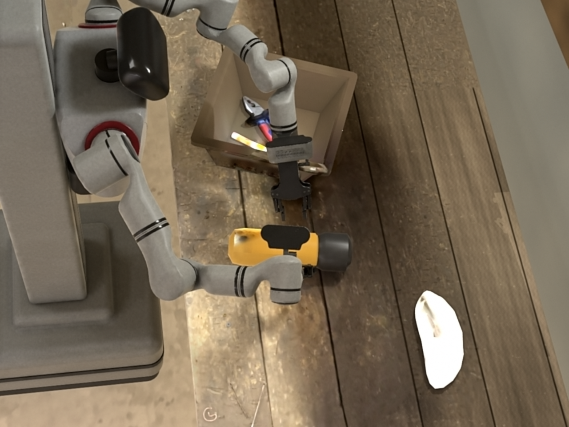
1. Guess the length of the white rag. I need it in metres. Leave out the unit.
0.21
2. Is the width of the white rag above 0.2 meters? True or false?
False.
3. How far does the white rag lie from the point of view of this shot (metres)? Leave out the unit.
2.16
